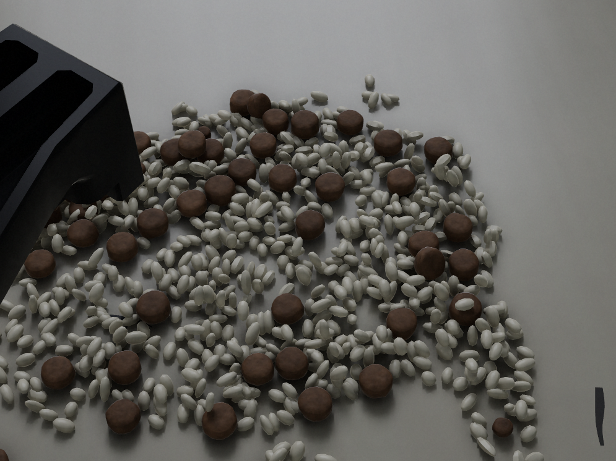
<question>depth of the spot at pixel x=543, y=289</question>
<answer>8.9 inches</answer>
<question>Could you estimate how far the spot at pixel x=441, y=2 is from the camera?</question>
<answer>11.4 inches</answer>
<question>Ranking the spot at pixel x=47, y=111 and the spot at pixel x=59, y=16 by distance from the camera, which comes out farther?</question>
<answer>the spot at pixel x=59, y=16</answer>
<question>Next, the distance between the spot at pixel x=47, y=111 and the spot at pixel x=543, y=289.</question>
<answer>5.5 inches</answer>
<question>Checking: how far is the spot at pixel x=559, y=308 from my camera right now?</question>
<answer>8.8 inches</answer>
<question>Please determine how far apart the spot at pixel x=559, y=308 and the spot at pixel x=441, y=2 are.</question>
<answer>4.4 inches</answer>
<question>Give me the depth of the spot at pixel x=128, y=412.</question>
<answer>8.1 inches</answer>
